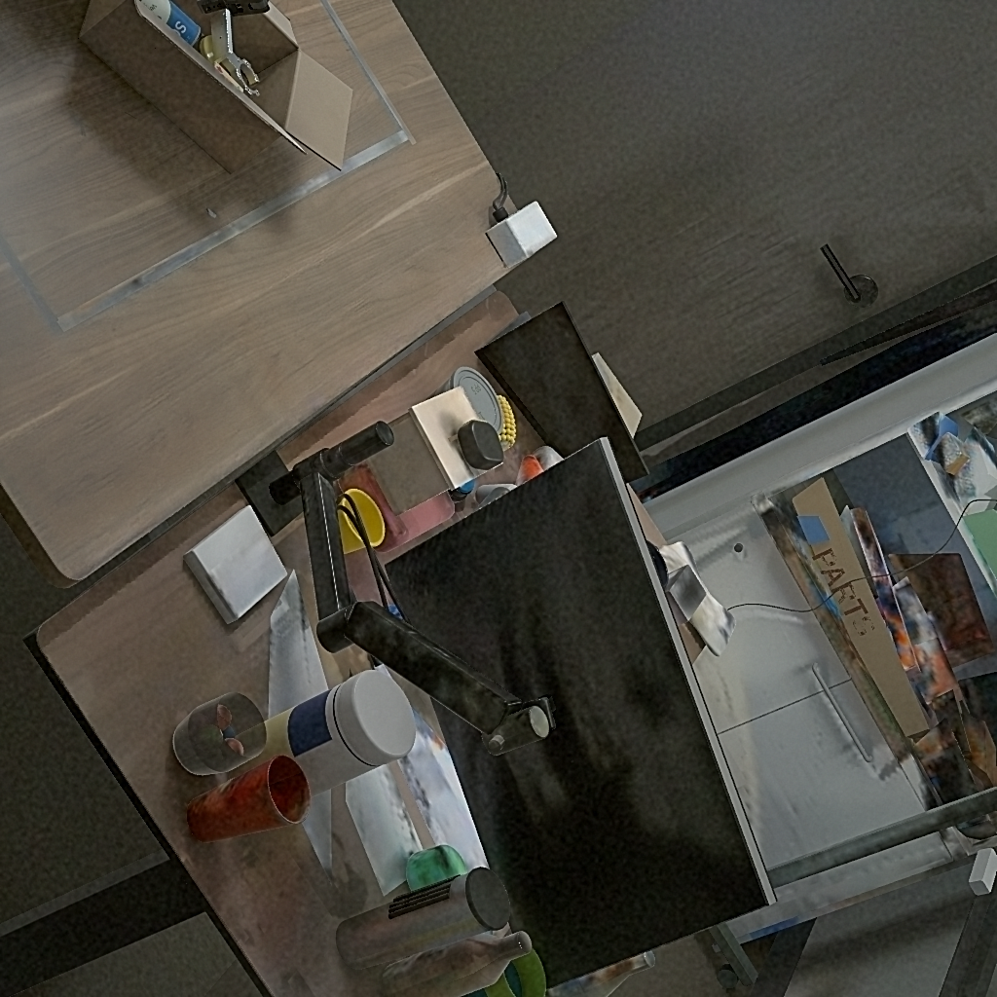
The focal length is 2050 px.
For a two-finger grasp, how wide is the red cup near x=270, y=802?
0.2 feet
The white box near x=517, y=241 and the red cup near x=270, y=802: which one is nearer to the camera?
The red cup
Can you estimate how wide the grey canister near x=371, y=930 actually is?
0.2 feet
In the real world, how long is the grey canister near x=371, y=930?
0.7 feet
